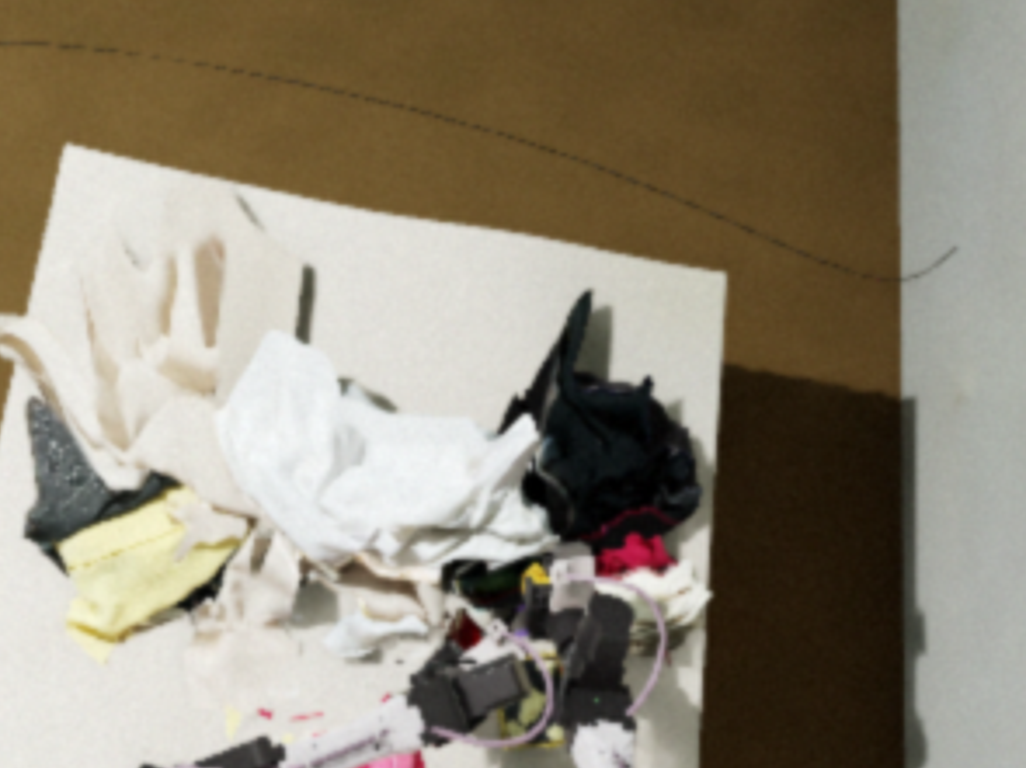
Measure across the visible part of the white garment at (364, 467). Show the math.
Actual size ≈ 44.8 cm
Opposite edges: (215, 416), (552, 532)
Size in the image = sqrt((552 - 215)^2 + (532 - 416)^2) = 356 px
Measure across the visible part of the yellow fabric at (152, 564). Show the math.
Actual size ≈ 13.5 cm
Opposite edges: (115, 518), (180, 600)
Size in the image = sqrt((180 - 115)^2 + (600 - 518)^2) = 105 px
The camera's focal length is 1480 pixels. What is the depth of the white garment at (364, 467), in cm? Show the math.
Distance from the camera = focal length * actual size / size in the image = 1480 * 44.8 / 356 = 186.2 cm
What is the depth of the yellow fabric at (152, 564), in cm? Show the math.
Distance from the camera = focal length * actual size / size in the image = 1480 * 13.5 / 105 = 190.3 cm
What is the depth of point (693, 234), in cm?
303.0
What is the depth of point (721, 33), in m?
3.178
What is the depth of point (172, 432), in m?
1.882
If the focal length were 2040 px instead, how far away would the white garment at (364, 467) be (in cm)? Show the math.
Distance from the camera = focal length * actual size / size in the image = 2040 * 44.8 / 356 = 256.7 cm
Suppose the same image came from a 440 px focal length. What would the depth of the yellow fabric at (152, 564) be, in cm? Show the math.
Distance from the camera = focal length * actual size / size in the image = 440 * 13.5 / 105 = 56.6 cm
